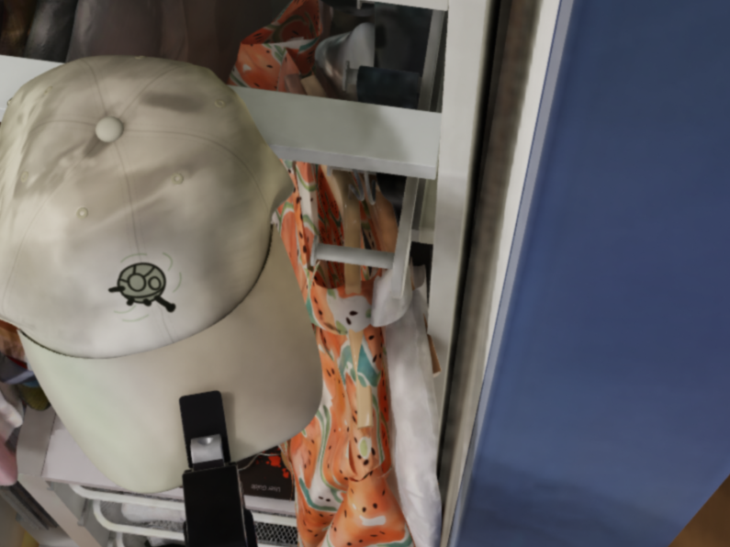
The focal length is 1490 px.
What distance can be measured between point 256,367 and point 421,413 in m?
0.370

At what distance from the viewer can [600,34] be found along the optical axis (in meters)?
0.427

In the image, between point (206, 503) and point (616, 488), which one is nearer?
point (206, 503)

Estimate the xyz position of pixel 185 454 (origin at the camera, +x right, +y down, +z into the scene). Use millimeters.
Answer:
(-92, 93, 768)

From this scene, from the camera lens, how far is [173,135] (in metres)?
0.786

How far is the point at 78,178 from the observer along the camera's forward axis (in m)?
0.782

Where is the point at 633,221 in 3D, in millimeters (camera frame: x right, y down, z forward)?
(97, -19, 536)

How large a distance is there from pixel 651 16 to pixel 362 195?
2.022 feet

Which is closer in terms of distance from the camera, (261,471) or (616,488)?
(616,488)

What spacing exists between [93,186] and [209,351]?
0.104 meters

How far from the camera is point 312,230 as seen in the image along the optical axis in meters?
1.230

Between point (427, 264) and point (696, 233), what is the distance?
63.4 cm

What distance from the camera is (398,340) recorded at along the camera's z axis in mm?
1133

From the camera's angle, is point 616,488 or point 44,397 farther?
point 44,397

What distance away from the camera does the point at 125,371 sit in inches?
30.85

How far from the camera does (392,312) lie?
111.3 centimetres

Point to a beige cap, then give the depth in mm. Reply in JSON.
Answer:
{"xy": [164, 273], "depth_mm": 778}

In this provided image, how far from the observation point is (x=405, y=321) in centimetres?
113.1
